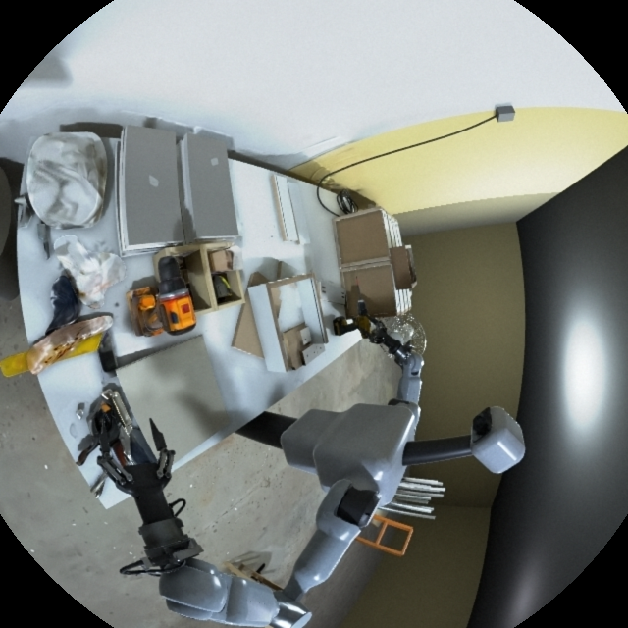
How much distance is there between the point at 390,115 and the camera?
79.6 cm

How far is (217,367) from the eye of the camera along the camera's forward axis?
28.08 inches

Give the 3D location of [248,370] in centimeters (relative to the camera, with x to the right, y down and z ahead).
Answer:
(-21.6, 18.7, 81.6)

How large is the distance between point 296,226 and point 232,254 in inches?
18.34

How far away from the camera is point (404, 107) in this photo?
733 millimetres

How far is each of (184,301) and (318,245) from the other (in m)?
0.919

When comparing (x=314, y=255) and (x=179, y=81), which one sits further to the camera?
(x=314, y=255)

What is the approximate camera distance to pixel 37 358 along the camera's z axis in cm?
28.8

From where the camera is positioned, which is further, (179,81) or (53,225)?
(179,81)

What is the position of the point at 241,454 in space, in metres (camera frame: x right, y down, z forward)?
(-0.569, 1.111, 1.761)

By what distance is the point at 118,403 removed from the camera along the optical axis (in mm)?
440

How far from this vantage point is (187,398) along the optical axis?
1.971 feet

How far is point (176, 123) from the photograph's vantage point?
0.614m

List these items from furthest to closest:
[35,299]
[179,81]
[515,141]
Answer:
[515,141] → [179,81] → [35,299]

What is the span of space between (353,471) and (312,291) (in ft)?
2.211

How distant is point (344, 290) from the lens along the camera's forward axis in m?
1.399

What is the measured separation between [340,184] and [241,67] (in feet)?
4.185

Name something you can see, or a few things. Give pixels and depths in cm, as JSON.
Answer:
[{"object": "crumpled white sheet", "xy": [87, 273], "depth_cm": 40.8}, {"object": "orange power drill", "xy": [173, 295], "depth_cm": 39.6}, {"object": "grey panel", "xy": [205, 183], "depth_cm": 59.8}]
